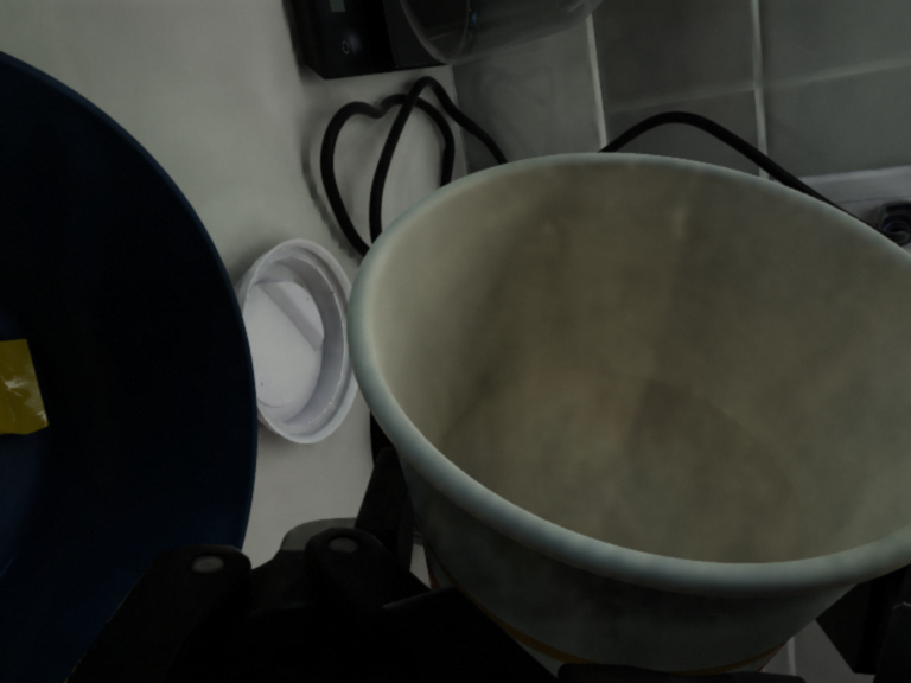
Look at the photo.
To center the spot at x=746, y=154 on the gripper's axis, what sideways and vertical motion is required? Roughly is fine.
13 centimeters to the right / 6 centimeters up.
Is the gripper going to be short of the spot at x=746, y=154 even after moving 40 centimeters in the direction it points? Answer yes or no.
No.
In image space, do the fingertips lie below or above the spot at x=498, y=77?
In the picture, the fingertips are below the spot at x=498, y=77.
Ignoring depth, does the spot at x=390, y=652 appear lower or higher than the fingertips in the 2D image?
The spot at x=390, y=652 is lower in the 2D image.
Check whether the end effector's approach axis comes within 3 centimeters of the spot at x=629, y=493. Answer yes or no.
Yes.
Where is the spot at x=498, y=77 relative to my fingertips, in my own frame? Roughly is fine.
1 centimeter to the left / 11 centimeters up / 43 centimeters forward.
